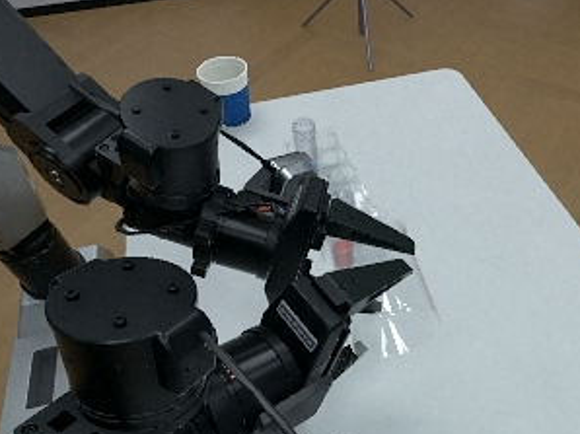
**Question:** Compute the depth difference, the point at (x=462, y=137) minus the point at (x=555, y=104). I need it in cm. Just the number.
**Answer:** -116.9

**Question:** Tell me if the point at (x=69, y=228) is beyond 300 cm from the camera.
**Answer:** No.

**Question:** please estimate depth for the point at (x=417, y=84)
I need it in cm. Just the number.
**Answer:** 88.5

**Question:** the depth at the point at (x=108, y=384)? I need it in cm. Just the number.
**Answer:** 19.8

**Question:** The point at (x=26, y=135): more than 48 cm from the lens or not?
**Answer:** No.

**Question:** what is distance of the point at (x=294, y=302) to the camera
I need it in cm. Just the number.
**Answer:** 27.6

